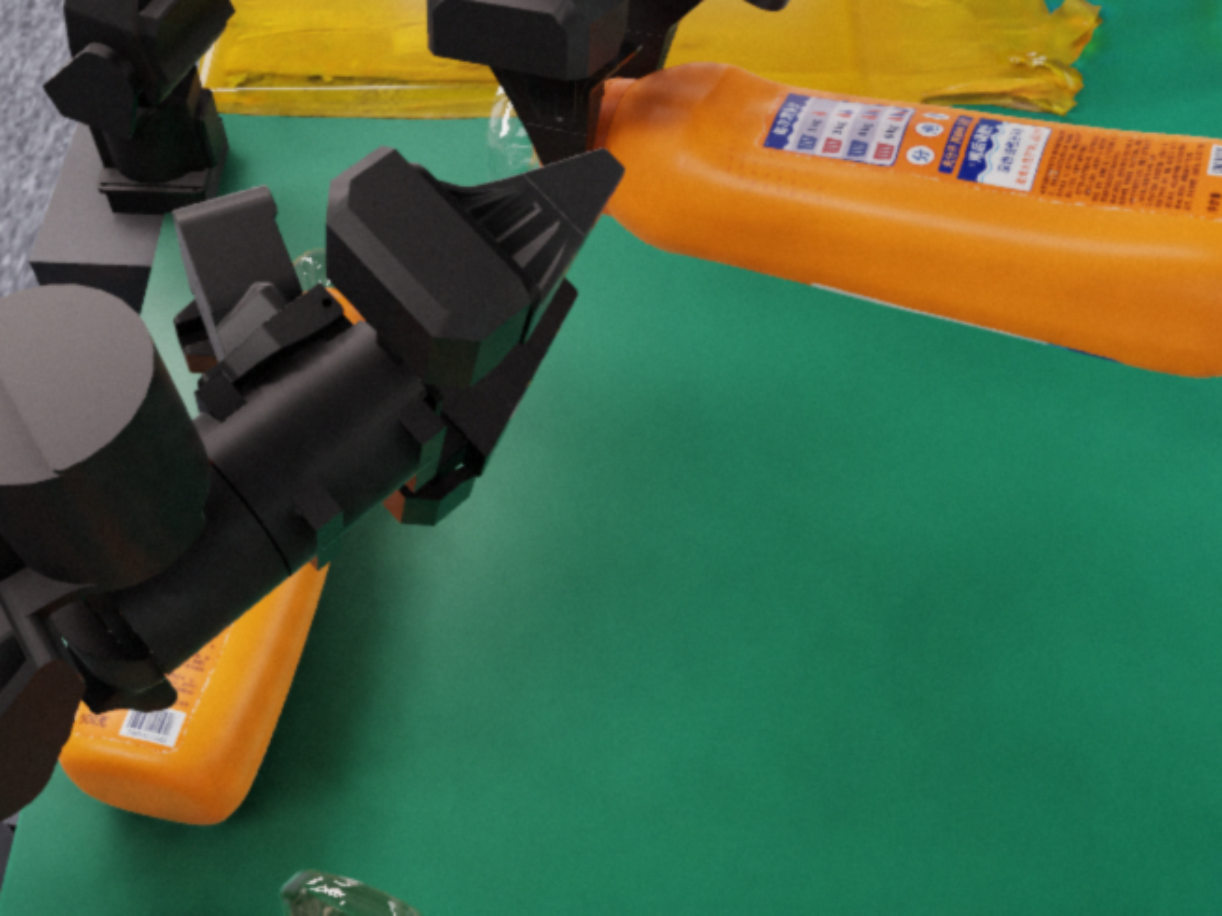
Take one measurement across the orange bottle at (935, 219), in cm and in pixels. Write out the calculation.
Real size ≈ 8.0 cm
Edges: (920, 313), (954, 108)
Size in pixels = √((954 − 920)² + (313 − 108)²) = 208 px
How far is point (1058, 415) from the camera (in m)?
0.747
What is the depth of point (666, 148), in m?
0.515
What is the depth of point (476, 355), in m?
0.370
